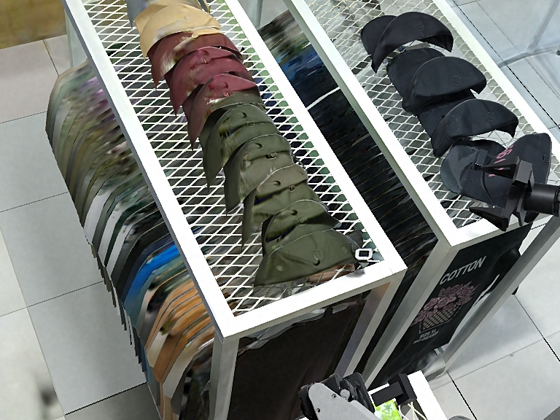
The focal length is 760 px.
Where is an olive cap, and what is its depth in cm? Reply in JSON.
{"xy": [309, 222], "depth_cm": 142.7}
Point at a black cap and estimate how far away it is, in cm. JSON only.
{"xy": [416, 25], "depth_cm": 176.6}
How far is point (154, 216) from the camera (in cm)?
176.7
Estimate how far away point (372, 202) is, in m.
1.861
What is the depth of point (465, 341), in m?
2.330
